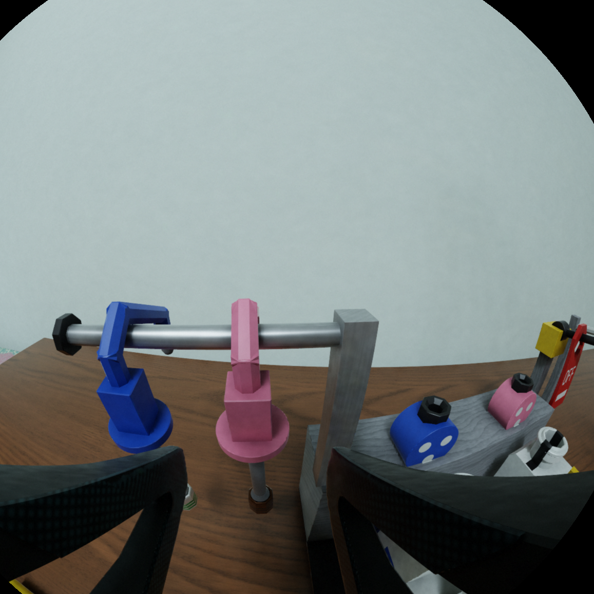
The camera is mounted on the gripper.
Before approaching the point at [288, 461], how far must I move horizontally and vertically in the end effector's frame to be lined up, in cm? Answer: Move the gripper 2.6 cm to the right and 11.8 cm down.
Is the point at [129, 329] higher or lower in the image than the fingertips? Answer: In the image, the point at [129, 329] appears higher than the fingertips.
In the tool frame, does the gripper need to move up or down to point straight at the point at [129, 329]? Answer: To aim directly at the point at [129, 329], the end effector must shift, in its own frame, up.
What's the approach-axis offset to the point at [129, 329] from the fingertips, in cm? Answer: It's 3.1 cm.
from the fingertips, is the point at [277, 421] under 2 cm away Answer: No.
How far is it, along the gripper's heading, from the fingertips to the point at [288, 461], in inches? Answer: 6.7 in along the approach axis.
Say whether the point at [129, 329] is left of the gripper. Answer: Yes.
